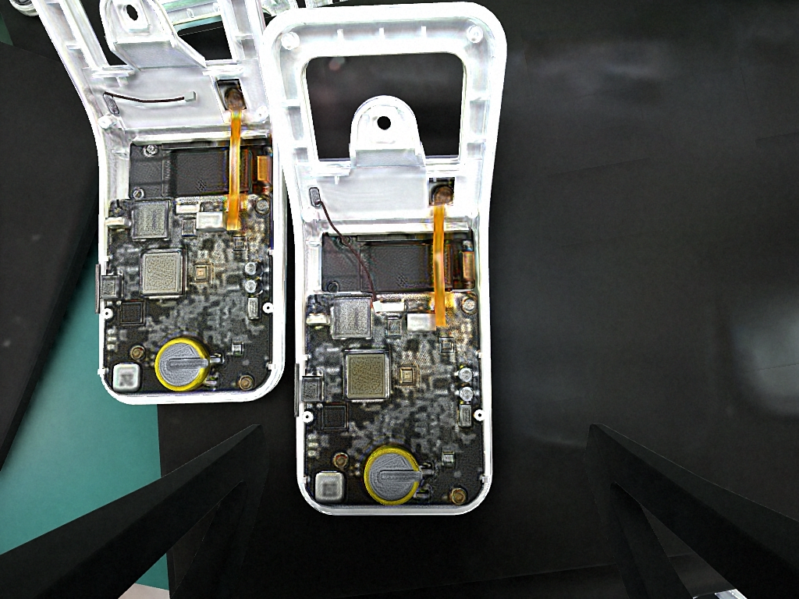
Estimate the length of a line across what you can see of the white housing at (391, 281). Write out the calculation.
Physical span ≈ 17.0 cm
Edge pixels: (381, 4), (401, 515)
Span in pixels = √((401 - 381)² + (515 - 4)²) = 511 px
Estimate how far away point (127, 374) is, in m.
0.16
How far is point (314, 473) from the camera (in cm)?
14.9
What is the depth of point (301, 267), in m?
0.16
